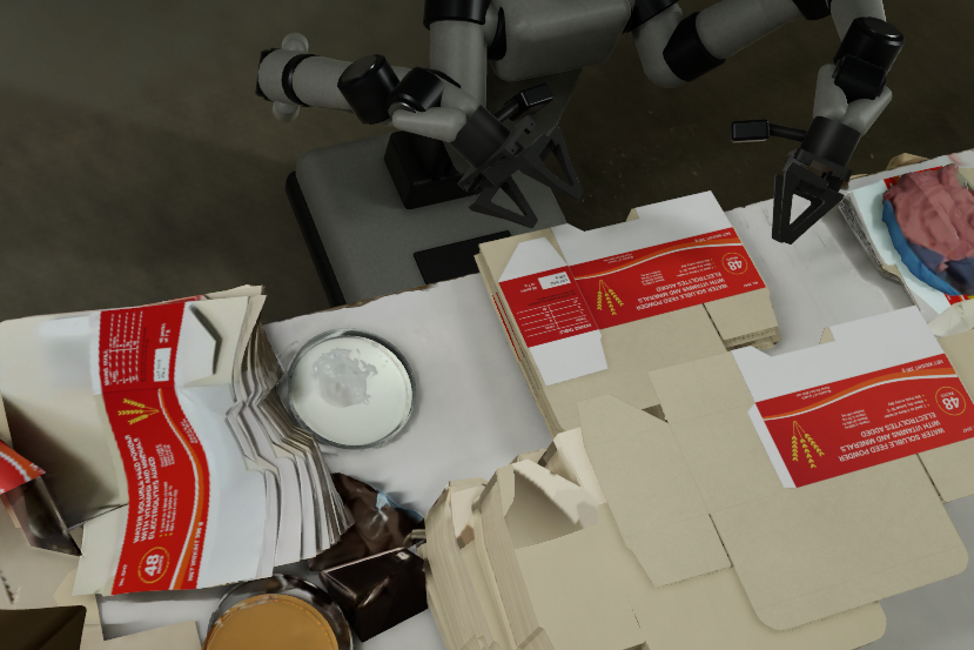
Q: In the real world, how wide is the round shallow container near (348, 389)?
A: around 0.5 ft
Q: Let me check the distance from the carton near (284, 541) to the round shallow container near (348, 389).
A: around 0.7 ft
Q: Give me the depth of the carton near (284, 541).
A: around 4.3 ft
